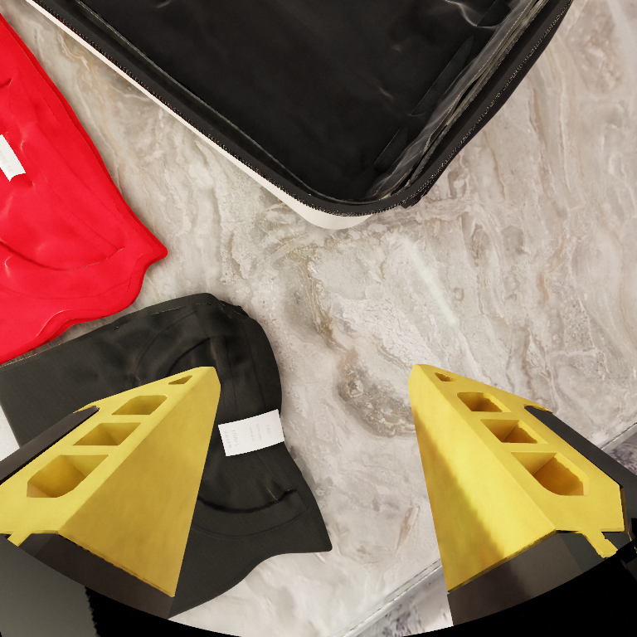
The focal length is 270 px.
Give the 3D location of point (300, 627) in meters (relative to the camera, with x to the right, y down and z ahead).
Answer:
(-0.018, 0.316, 0.278)

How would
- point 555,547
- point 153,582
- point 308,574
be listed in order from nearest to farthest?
point 555,547 < point 153,582 < point 308,574

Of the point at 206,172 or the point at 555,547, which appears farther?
the point at 206,172

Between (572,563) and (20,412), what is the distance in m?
0.328

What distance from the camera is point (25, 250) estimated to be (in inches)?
8.43

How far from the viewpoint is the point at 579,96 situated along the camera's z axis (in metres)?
0.263

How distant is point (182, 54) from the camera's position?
0.684 ft

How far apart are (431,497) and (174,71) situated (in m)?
0.313

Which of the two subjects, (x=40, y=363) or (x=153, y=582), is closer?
(x=153, y=582)

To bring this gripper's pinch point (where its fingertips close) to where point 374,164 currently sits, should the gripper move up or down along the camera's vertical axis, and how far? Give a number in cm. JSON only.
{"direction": "up", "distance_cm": 14.8}

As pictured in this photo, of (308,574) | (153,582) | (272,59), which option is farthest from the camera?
(308,574)

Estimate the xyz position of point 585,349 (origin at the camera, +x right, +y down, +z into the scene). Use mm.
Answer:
(282, 33, 287)

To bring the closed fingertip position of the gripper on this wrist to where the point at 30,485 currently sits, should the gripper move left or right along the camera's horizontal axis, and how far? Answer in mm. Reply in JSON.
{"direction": "left", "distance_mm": 53}

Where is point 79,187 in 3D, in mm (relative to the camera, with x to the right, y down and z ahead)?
(-184, -100, 209)

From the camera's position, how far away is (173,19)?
207 mm

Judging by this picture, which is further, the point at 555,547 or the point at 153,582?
the point at 153,582

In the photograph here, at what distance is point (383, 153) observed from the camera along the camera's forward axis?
8.39 inches

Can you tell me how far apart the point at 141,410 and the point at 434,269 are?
255 millimetres

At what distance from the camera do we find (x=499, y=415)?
70mm

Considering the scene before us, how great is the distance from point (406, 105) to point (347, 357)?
216 mm

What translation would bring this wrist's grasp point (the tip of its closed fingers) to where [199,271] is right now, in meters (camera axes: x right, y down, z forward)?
(-0.103, -0.063, 0.134)

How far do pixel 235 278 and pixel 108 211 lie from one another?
0.349 ft

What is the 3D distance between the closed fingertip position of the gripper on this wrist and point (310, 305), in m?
0.150

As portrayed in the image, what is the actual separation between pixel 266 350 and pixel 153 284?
114 millimetres

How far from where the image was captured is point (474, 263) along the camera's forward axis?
0.870 feet

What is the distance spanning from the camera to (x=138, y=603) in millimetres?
62

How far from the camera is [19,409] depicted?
215mm
